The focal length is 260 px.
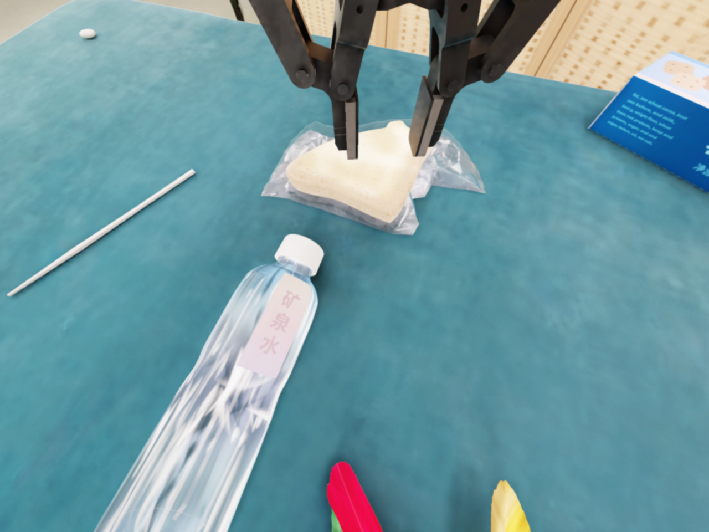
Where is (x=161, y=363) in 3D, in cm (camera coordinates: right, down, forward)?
(-14.0, 7.0, 18.7)

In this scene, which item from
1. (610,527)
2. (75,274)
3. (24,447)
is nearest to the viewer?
(610,527)

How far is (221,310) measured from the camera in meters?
0.201

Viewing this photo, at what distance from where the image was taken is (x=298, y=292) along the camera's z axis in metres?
0.155

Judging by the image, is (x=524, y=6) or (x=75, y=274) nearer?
(x=524, y=6)

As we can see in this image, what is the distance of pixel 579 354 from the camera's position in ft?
0.579

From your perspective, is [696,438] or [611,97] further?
[611,97]

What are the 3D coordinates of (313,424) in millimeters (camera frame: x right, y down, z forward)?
(-26, 102, 167)

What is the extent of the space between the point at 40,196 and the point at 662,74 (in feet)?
1.884

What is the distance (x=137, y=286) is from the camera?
0.696 ft

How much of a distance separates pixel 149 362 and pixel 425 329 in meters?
0.202

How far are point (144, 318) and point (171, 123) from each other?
0.738 feet

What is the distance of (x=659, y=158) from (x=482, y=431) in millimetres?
289

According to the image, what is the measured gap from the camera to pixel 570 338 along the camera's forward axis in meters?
0.181

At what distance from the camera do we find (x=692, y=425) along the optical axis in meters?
0.158

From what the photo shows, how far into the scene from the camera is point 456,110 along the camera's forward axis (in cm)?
27.9

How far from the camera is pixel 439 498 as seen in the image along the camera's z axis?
149mm
